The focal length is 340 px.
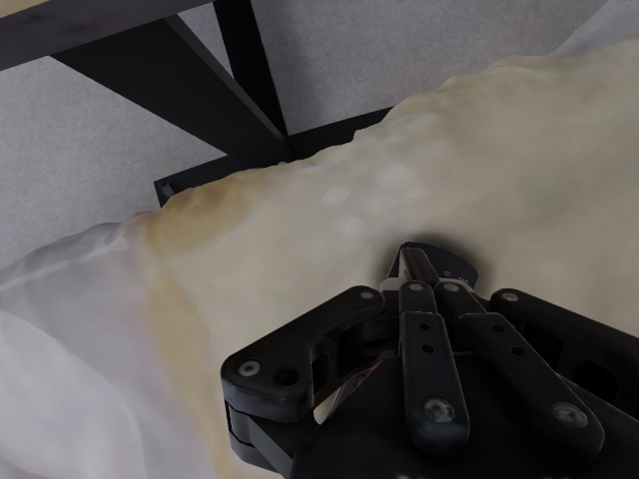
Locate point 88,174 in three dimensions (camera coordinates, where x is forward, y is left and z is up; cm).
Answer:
(95.3, 62.4, 17.7)

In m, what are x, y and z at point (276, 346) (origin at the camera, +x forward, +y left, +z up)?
(0.091, 0.011, -0.029)

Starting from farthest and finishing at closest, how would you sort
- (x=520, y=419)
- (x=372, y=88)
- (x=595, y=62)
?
(x=372, y=88) → (x=595, y=62) → (x=520, y=419)

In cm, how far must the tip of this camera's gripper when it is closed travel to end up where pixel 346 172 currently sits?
8.0

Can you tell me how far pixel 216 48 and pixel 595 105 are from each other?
947 millimetres

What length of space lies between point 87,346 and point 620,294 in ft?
1.085

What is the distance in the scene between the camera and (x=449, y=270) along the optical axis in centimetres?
18.9

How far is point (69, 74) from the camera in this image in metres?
0.951

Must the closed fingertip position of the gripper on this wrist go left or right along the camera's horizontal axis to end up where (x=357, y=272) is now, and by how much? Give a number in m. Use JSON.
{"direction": "left", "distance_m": 0.022}

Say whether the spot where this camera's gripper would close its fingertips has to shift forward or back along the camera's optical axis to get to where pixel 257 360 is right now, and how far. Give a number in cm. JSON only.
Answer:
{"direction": "back", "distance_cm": 7.8}

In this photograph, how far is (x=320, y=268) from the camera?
0.672 ft

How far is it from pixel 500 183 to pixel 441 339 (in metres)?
0.147

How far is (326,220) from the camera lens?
0.680ft

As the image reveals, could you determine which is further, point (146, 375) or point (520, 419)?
point (146, 375)

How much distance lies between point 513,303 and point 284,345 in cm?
7.5

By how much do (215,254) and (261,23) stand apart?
0.899 meters

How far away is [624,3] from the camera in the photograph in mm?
307

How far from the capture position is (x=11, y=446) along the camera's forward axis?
23.5 centimetres

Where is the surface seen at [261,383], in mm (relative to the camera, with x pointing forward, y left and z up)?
(79, 13, -33)

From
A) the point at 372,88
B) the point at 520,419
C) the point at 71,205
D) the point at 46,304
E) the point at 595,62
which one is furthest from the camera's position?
the point at 71,205

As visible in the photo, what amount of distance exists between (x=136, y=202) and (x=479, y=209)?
954mm

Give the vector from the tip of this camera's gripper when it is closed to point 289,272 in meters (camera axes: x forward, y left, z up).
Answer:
(0.041, 0.063, -0.007)

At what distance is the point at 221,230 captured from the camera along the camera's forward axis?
22.2 centimetres

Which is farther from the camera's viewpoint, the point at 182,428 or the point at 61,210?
the point at 61,210

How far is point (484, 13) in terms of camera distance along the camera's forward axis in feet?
2.767

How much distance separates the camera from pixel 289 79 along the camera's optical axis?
2.937 ft

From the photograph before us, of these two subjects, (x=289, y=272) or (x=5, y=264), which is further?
(x=5, y=264)
